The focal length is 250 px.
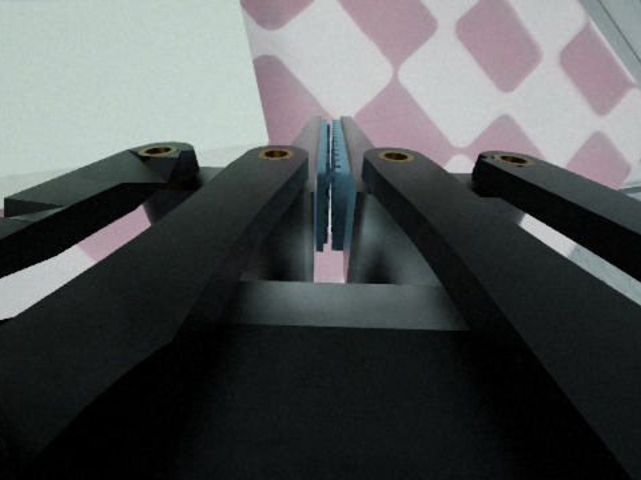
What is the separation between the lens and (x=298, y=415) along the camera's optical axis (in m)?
0.016

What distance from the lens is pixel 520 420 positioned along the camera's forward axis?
1.6cm

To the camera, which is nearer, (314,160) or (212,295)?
(212,295)

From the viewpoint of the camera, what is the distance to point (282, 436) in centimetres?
1.5

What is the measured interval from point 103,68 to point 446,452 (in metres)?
0.195

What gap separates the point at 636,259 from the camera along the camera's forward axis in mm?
25

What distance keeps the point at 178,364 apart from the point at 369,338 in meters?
0.013

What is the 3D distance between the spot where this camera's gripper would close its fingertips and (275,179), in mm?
79

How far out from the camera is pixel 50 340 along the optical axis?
15mm

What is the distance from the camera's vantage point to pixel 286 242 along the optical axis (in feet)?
0.154

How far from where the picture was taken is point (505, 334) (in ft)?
0.054

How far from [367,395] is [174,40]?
0.618 feet

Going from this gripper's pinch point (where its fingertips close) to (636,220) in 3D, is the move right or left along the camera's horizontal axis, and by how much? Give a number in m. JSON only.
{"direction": "right", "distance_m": 0.030}

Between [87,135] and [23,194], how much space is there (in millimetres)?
139

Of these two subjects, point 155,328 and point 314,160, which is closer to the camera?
point 155,328

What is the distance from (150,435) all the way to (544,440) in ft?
0.070

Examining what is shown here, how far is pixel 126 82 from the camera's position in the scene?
132 millimetres

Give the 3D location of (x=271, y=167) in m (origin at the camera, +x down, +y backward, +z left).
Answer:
(-0.011, -0.038, 0.007)

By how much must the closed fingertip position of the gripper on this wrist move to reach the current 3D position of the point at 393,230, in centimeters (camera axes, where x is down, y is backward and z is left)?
(3.8, 6.1, -0.9)

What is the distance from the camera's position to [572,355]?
0.014 m

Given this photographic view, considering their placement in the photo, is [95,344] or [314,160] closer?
[95,344]

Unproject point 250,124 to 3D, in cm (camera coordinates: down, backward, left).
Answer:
(-6.6, -14.3, 4.0)

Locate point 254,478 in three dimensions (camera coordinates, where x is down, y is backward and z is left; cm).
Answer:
(1.3, -1.3, 0.4)
